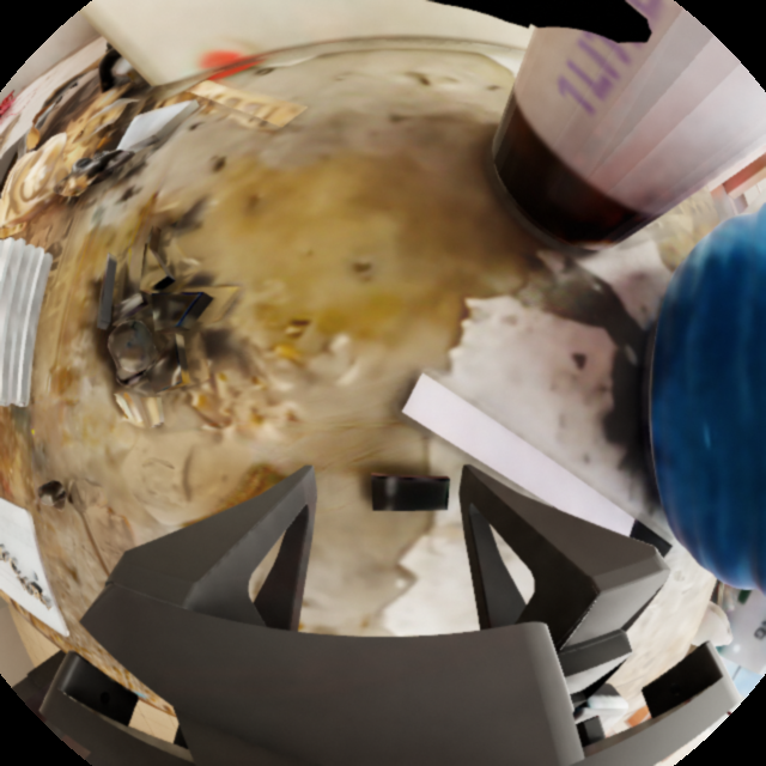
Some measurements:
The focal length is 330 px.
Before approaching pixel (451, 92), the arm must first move 2 in to the right and 7 in up.
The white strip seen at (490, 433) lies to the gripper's right.
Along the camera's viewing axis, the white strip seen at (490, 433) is 5 in out.
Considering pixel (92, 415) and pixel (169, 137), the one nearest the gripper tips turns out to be pixel (92, 415).
